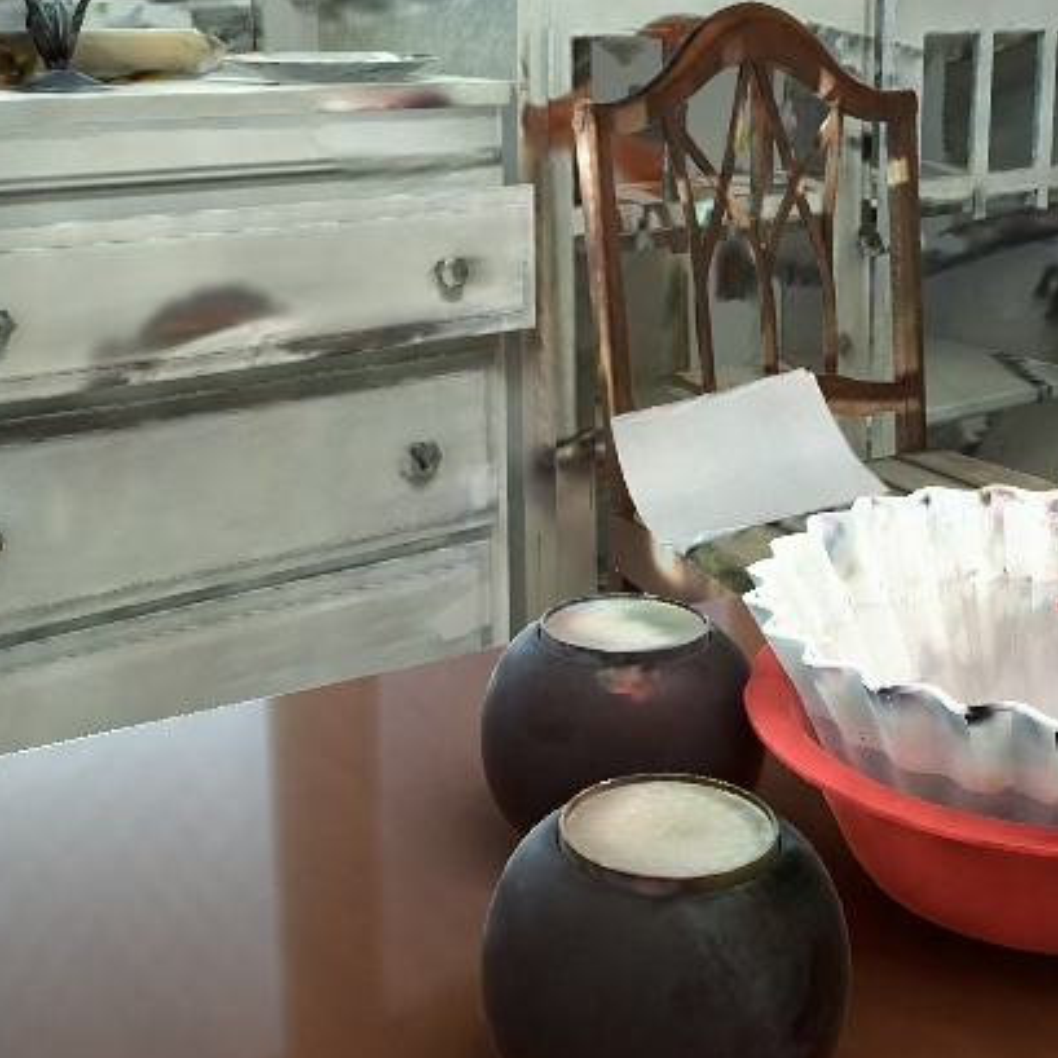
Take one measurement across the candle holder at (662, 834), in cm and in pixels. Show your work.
Real span ≈ 4.1 cm
Edges: (558, 834), (778, 834)
Span in pixels = 778 - 558 = 220 px
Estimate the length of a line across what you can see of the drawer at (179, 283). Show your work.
Real span ≈ 14.8 cm
Edges: (173, 212), (189, 377)
Span in pixels = sqrt((189 - 173)^2 + (377 - 212)^2) = 166 px
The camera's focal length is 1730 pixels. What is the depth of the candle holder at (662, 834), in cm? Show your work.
Distance = focal length * real span / span in pixels = 1730 * 4.1 / 220 = 32.2 cm
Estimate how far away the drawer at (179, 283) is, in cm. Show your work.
Distance = focal length * real span / span in pixels = 1730 * 14.8 / 166 = 154.2 cm
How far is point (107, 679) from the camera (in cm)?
162.0
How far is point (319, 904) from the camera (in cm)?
39.9
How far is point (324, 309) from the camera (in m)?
1.605
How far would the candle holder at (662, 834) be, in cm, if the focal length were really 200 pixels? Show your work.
Distance = focal length * real span / span in pixels = 200 * 4.1 / 220 = 3.7 cm
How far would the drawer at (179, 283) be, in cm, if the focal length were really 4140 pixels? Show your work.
Distance = focal length * real span / span in pixels = 4140 * 14.8 / 166 = 369.1 cm
